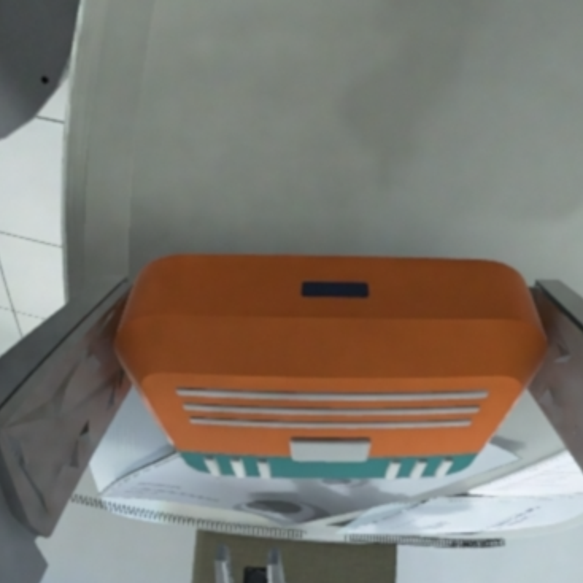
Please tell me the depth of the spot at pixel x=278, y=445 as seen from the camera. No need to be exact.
7 cm.
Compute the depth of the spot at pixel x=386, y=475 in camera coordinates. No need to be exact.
8 cm.
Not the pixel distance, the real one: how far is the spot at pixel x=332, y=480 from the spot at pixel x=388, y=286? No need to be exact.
32 cm.
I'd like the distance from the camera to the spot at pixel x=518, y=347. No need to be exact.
5 cm.
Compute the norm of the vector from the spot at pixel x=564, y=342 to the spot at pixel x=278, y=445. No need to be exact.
4 cm.
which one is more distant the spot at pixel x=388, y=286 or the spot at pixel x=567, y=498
The spot at pixel x=567, y=498.
